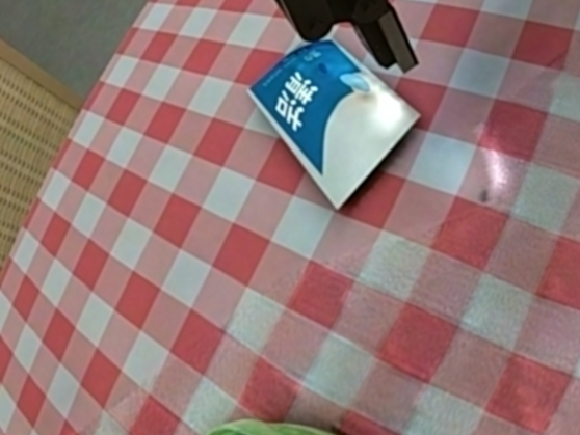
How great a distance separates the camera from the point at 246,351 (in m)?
0.289

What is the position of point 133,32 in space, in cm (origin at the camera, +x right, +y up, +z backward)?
(-14.8, 16.9, -45.6)

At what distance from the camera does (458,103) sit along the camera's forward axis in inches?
10.90

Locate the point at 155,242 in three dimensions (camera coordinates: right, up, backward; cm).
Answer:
(-9.1, -1.7, -35.0)

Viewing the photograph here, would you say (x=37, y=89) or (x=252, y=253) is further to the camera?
(x=37, y=89)

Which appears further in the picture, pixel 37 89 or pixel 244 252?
pixel 37 89

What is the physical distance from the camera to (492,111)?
265 millimetres

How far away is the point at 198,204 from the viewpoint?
34.3cm

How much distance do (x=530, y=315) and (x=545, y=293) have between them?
0.012 m

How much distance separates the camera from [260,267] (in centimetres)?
30.3

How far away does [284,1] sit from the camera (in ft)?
0.465

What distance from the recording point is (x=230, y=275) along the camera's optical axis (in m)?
0.312

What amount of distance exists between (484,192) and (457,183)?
16mm

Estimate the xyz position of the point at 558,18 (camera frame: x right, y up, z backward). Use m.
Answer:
(0.155, 0.115, -0.262)

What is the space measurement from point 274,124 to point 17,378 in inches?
11.52

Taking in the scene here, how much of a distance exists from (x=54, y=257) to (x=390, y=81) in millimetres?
293

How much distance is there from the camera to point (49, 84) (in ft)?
3.292

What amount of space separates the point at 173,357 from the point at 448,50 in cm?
24.9

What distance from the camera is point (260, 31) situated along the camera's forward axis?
0.372 meters

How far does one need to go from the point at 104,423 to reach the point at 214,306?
11.7cm
